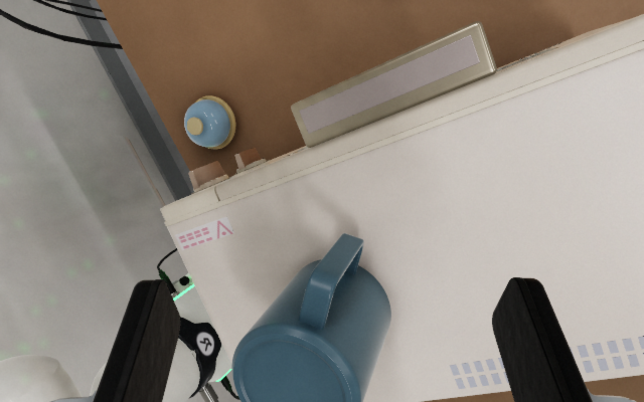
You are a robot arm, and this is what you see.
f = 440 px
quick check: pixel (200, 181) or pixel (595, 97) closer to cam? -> The nearer one is pixel (595, 97).
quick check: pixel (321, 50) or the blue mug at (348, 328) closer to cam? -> The nearer one is the blue mug at (348, 328).
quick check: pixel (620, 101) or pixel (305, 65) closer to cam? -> The nearer one is pixel (620, 101).
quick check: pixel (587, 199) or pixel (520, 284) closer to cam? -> The nearer one is pixel (520, 284).
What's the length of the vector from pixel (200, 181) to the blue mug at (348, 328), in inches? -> About 7.7 in.
